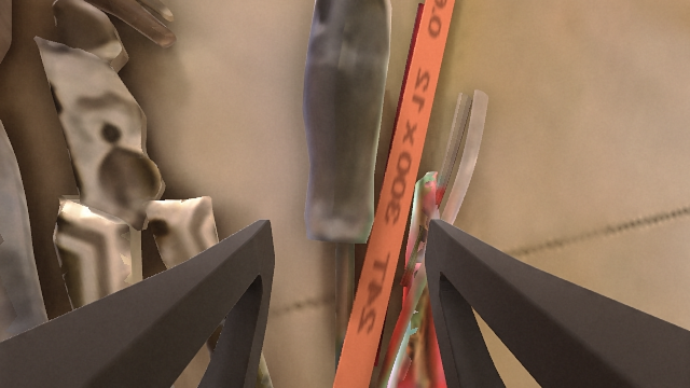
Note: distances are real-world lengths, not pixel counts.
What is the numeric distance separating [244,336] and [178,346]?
0.03m

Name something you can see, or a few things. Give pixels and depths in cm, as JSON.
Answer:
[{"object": "screwdriver", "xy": [336, 46], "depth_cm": 12.9}, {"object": "orange hacksaw blade", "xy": [424, 86], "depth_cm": 16.3}]

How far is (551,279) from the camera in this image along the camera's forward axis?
0.05m

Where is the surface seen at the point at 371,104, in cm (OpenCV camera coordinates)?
(1.0, -3.4, 13.4)

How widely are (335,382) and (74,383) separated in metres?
0.12

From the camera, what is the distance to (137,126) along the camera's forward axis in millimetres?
121

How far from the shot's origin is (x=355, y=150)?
5.21 inches

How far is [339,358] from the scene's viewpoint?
0.479 feet

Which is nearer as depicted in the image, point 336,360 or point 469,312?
point 469,312

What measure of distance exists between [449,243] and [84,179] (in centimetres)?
11.6

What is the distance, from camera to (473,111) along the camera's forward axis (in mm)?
160

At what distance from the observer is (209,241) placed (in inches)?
4.87

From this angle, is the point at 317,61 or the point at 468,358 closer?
the point at 468,358

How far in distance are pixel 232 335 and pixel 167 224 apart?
61mm

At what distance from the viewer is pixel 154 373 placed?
0.04 metres

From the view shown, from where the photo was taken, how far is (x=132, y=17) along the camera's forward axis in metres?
0.13

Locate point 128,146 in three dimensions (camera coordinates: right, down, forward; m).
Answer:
(-0.073, -0.016, 0.120)

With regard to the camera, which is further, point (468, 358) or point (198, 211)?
point (198, 211)
